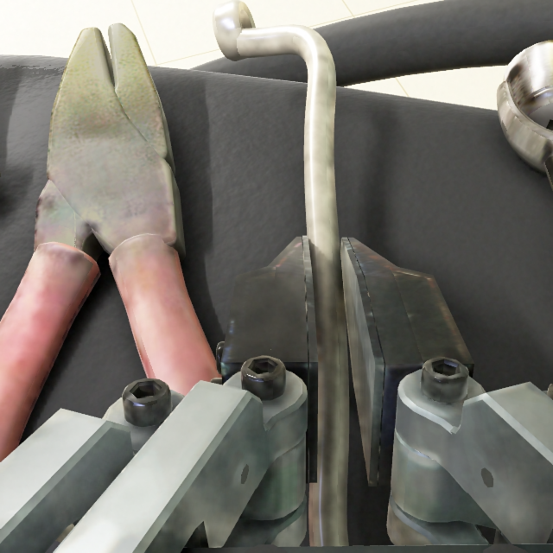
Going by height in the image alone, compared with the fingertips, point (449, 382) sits lower.
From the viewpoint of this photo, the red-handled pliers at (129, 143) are 16.3 cm away.
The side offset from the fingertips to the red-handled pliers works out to 4.9 cm to the left.
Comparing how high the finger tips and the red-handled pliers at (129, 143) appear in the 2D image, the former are lower.
